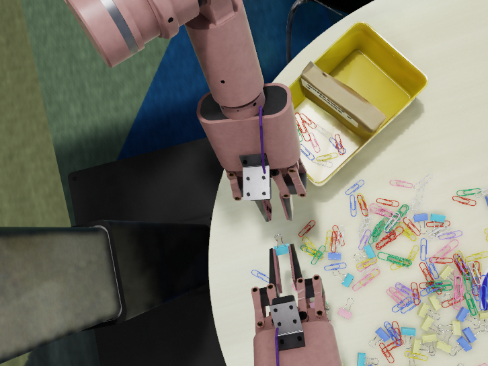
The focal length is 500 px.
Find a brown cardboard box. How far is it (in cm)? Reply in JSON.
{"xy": [328, 87], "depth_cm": 66.6}
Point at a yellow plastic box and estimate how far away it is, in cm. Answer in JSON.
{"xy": [361, 45], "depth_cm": 75.3}
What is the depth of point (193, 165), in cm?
125.5
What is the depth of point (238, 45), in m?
0.383
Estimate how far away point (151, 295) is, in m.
0.753
